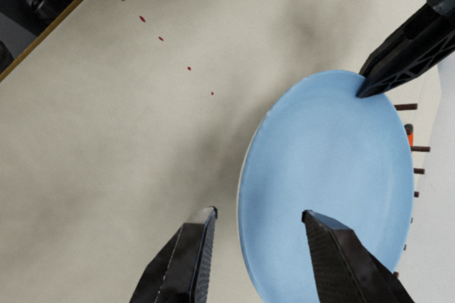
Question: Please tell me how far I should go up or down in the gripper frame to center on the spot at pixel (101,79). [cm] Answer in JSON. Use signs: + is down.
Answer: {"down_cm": -5.3}

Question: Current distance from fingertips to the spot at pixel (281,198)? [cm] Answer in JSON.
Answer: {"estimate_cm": 8.7}

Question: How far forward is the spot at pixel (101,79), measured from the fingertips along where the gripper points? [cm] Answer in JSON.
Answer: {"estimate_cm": 7.8}

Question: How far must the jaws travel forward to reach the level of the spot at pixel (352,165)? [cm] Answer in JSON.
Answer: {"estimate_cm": 12.7}

